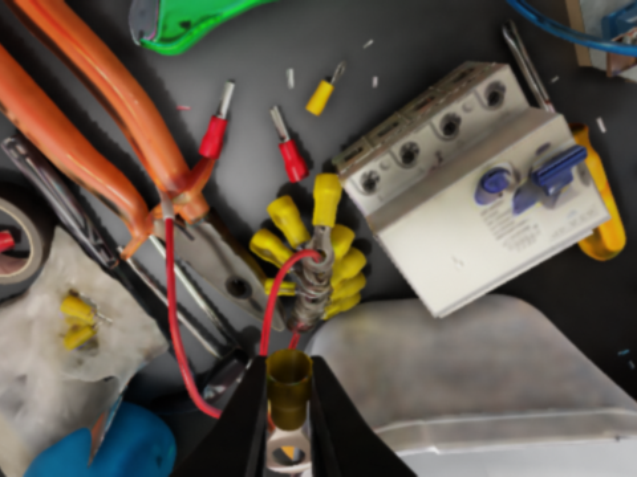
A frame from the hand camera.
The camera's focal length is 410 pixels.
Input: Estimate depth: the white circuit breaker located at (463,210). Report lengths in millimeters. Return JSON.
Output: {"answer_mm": 156}
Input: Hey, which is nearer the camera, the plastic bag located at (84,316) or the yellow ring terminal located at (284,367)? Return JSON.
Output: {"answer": "yellow ring terminal"}
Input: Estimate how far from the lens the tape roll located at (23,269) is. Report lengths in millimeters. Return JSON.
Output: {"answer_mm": 206}
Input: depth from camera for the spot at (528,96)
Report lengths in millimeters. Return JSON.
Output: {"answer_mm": 210}
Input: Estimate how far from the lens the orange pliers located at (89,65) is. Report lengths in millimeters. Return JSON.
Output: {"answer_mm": 167}
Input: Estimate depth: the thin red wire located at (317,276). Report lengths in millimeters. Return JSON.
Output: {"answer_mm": 204}
